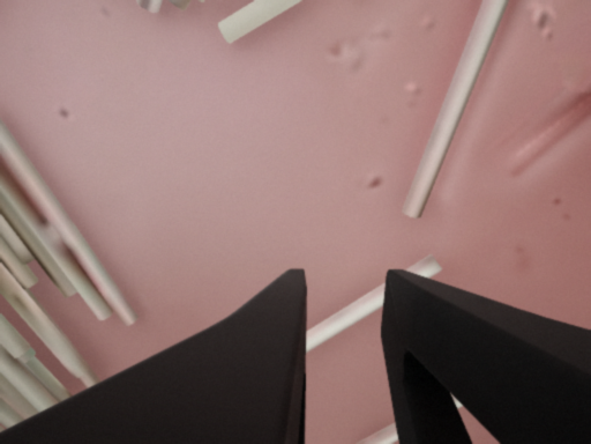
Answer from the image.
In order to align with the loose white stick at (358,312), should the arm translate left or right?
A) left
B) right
B
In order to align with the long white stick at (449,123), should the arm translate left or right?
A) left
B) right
B
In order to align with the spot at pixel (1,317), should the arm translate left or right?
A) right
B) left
B
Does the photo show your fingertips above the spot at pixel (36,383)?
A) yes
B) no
A
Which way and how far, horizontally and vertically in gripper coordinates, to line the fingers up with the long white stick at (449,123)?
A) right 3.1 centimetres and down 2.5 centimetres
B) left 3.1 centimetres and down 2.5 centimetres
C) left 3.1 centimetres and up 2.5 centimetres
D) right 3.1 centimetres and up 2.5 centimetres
D
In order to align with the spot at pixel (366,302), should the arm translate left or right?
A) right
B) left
A
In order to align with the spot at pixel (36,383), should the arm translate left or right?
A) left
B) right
A
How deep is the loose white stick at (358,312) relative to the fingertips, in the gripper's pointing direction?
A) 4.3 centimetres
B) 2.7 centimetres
A
